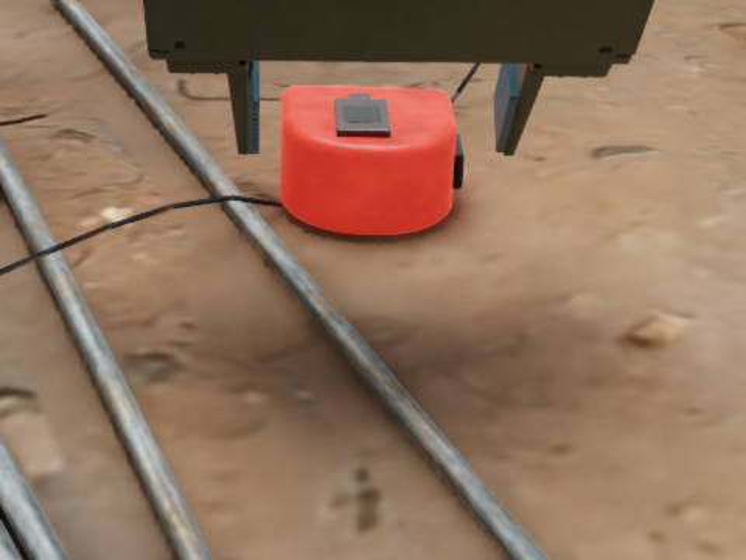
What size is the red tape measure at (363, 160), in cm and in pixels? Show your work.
Actual size ~ 6.9 cm
Edge pixels: (279, 160), (464, 160)
Size in pixels = 464 - 279 = 185 px
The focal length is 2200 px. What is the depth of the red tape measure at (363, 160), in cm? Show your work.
Distance from the camera = focal length * actual size / size in pixels = 2200 * 6.9 / 185 = 82.1 cm
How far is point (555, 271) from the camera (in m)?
0.794
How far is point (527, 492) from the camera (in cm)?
65.9
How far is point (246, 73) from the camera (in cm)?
72.3
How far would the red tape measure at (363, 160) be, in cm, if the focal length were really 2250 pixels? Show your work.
Distance from the camera = focal length * actual size / size in pixels = 2250 * 6.9 / 185 = 83.9 cm
